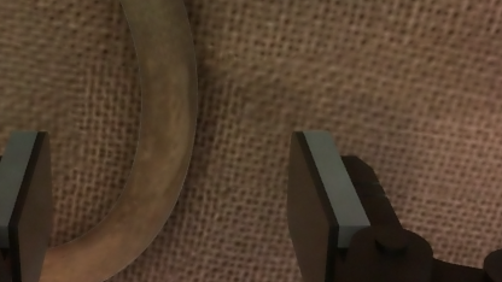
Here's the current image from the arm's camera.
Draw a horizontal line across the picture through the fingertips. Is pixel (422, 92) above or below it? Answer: above
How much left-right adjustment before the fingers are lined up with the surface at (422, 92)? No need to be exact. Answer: 6 centimeters to the right
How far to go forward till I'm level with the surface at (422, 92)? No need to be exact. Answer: 3 centimeters
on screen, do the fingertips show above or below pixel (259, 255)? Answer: above
